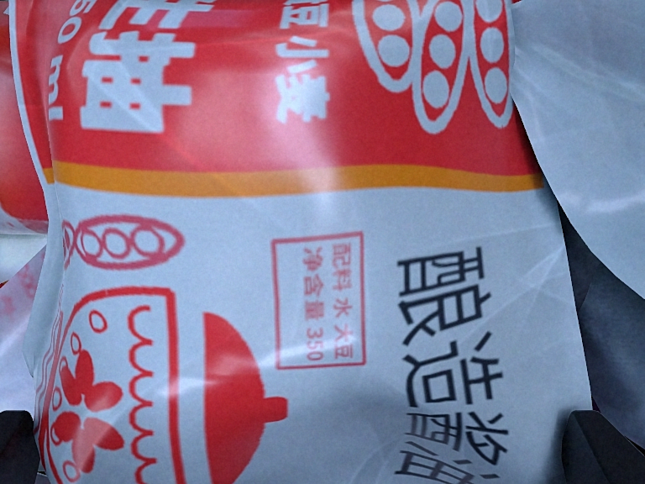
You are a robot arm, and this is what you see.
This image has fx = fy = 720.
Which is the far one, the surface at (25,305) or the surface at (621,77)?
surface at (25,305)
Please compute the straight-line distance between the surface at (549,355) and the surface at (25,305). Give it in cm. Round it. Just the number.
12
Distance of the surface at (558,320) from the lens, in cm? Round it. Just the number.
12
For this image, determine the depth of the surface at (500,120). Give it in cm. Round it. Just the number.
12
Estimate the camera's range to the surface at (549,355). Give it in cm. Round it. Just the number.
12
distance from the surface at (546,188) to the surface at (621,77), in cm? Round it. Just the number.
2
What is the depth value of the surface at (546,188), in cm? Round it. Just the number.
12
how far apart the surface at (385,97) and the surface at (558,320)
Give it in cm. Round it. Just the number.
5
